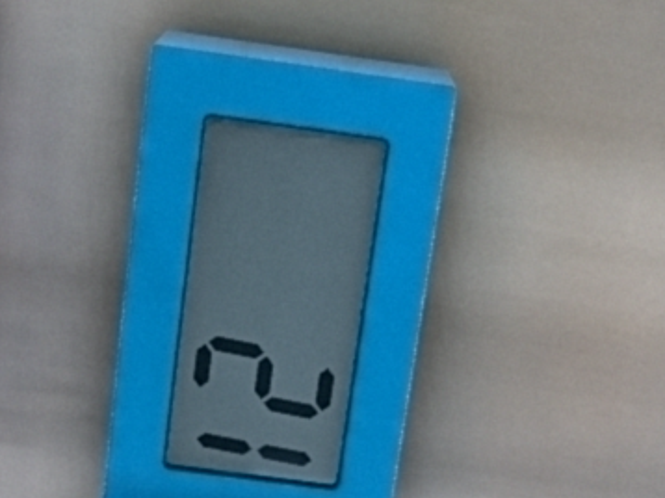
What's the spatial distance between point (517, 348) and the blue timer near (301, 248)? Round it. approximately 0.03 m
distance camera point (470, 177)
Round it. approximately 0.19 m
Estimate the camera's range to the blue timer near (301, 248). Round it. approximately 0.18 m
Estimate the distance between the camera and point (17, 497). Round it. approximately 0.20 m
Say whether point (467, 125) is located less than 0.4 m from the camera that shot this. True or false? true
Judging from the image, how far is point (470, 177) from point (17, 497)? Round it. approximately 0.07 m
Quick check: how far is point (143, 132) from point (467, 125)? Round it. approximately 0.04 m
